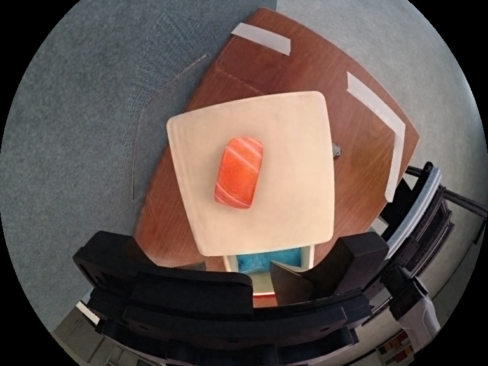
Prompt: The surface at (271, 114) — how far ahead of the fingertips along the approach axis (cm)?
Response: 3.7 centimeters

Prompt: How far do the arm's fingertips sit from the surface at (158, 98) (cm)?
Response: 21.1 centimeters

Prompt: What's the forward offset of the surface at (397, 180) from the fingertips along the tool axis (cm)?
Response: 9.8 centimeters

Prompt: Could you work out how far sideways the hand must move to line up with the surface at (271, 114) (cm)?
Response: Right 3.0 centimeters

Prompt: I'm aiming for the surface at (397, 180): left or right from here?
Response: Right

